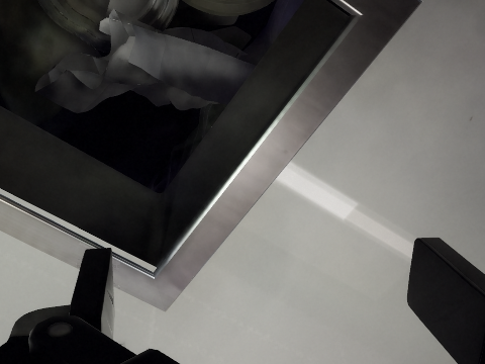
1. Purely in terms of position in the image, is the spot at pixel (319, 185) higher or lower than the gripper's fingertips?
Higher.
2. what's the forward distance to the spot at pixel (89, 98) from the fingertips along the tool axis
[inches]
Approximately 11.1 inches.
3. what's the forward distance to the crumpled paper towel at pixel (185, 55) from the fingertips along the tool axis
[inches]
Approximately 10.3 inches.
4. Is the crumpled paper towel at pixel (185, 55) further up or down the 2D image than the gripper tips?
Up.
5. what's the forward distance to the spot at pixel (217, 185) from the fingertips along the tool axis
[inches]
Approximately 3.8 inches.
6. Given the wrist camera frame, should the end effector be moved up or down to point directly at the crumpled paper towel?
Up.
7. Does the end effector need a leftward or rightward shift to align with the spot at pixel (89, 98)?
Left.
